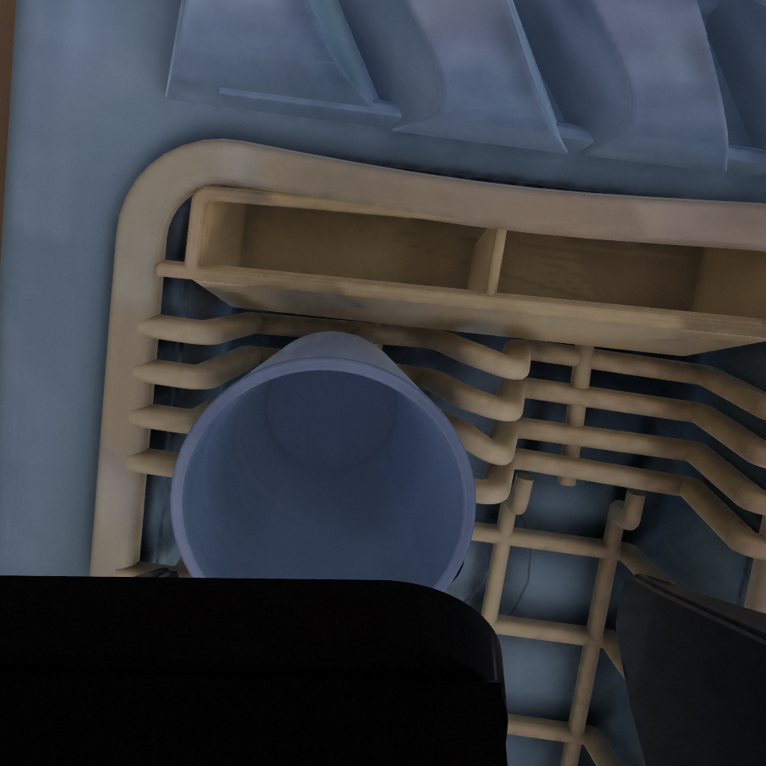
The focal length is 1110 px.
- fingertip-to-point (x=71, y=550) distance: 8.4 cm
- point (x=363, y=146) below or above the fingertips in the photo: Above
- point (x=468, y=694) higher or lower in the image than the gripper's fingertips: Lower
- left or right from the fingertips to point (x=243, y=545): Left
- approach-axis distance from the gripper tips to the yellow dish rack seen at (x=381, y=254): 9.5 cm
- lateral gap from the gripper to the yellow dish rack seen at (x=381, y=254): Left by 0.4 cm
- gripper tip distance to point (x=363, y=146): 8.3 cm
